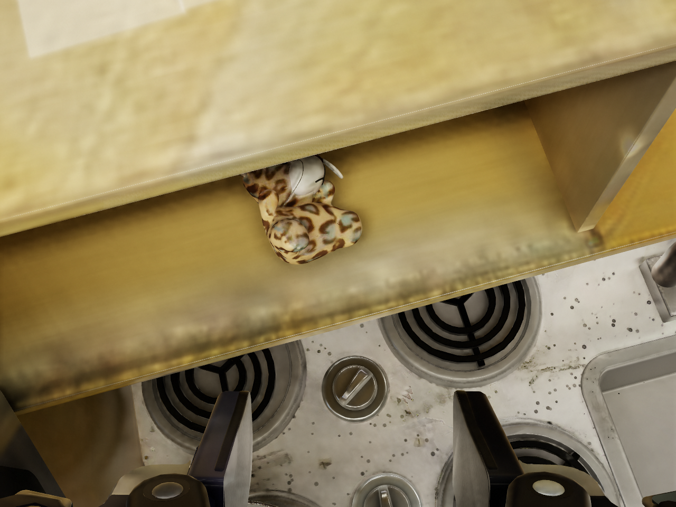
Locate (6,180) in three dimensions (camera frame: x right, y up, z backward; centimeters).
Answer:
(-8.8, 1.9, -19.3)

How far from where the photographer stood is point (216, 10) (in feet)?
0.68

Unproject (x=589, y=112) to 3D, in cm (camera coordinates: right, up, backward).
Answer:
(10.7, 6.0, -31.1)

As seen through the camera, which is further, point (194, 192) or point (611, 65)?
point (194, 192)

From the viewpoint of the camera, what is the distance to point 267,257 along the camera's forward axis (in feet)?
1.22

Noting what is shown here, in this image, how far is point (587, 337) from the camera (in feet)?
1.94

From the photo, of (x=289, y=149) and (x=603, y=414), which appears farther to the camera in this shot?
(x=603, y=414)

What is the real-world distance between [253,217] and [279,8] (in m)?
0.18

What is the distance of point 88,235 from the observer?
0.38 m

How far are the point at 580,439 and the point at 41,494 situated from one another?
0.52 m

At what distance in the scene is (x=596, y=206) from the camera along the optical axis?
13.15 inches

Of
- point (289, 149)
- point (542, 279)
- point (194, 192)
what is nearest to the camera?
point (289, 149)

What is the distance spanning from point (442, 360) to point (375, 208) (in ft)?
0.78

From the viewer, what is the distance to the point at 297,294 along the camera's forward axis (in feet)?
1.19

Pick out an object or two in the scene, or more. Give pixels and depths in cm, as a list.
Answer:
- stove knob (347,390): 56.7 cm
- stuffed toy animal (305,227): 34.2 cm

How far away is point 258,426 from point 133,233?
0.821ft

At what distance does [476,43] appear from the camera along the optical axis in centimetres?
19.8

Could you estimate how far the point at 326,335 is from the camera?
60.4 centimetres
